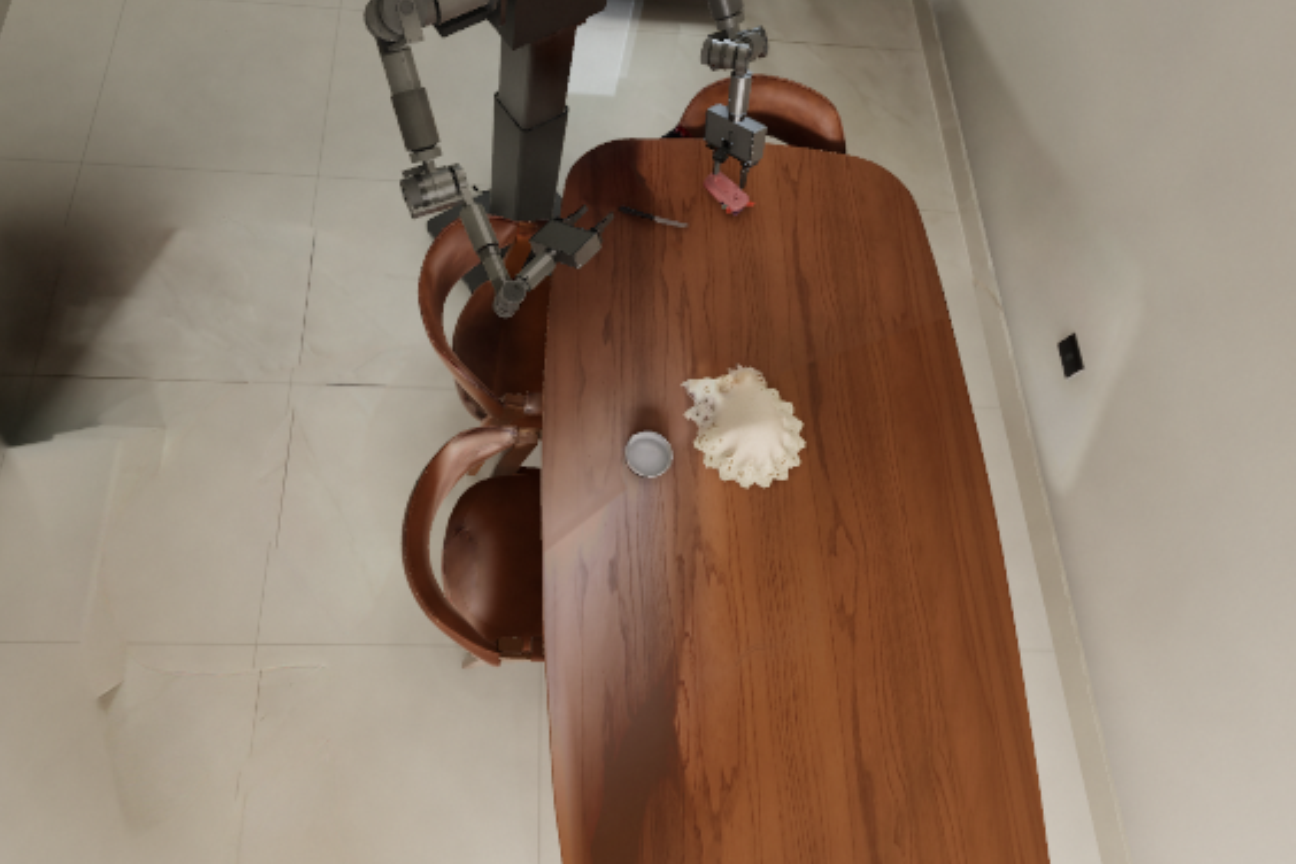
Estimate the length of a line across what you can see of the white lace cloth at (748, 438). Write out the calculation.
Real size: about 28.9 cm
Edges: (726, 370), (765, 487)
Apparent size = sqrt((765 - 726)^2 + (487 - 370)^2) = 123 px
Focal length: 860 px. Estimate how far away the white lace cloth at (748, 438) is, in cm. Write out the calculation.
Depth = focal length * real size / apparent size = 860 * 28.9 / 123 = 202.1 cm
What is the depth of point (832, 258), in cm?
227.2
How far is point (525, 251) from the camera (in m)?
2.37
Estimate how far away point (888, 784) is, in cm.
176.8
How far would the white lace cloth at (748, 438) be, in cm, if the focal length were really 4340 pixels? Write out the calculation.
Depth = focal length * real size / apparent size = 4340 * 28.9 / 123 = 1019.7 cm
